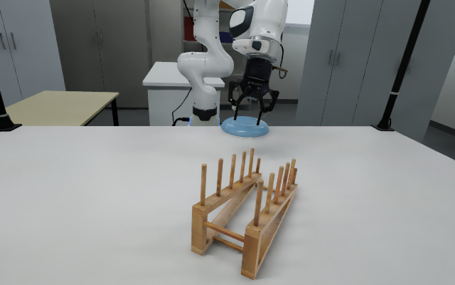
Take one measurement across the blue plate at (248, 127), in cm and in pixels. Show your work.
True span ≈ 19.0 cm
Edge pixels: (221, 124), (269, 128)
Apparent span = √((269 - 221)² + (128 - 124)²) = 48 px
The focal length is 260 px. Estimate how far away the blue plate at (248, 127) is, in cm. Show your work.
Distance from the camera = focal length × true span / apparent span = 260 × 19.0 / 48 = 102.9 cm
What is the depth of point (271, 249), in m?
0.493
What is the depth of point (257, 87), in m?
0.724
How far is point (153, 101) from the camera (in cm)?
198.4
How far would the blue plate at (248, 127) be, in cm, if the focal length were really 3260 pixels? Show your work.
Distance from the camera = focal length × true span / apparent span = 3260 × 19.0 / 48 = 1290.4 cm
